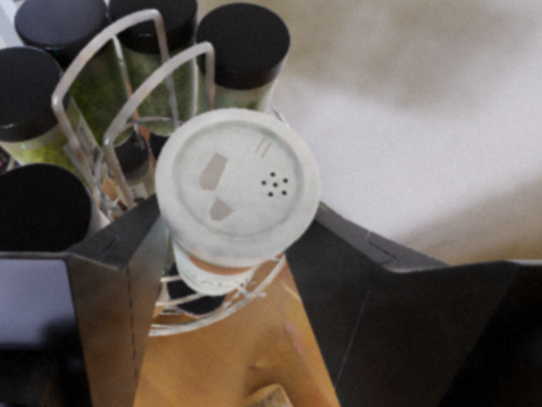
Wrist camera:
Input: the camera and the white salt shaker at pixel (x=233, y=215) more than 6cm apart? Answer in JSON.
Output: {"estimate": true}
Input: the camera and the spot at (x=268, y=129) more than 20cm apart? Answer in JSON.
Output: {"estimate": false}
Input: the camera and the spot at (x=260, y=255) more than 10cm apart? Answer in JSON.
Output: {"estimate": false}
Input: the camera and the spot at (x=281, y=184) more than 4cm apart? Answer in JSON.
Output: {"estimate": true}
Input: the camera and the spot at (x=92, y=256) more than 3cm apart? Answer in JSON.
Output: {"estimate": true}
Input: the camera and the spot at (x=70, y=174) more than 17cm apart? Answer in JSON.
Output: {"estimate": false}
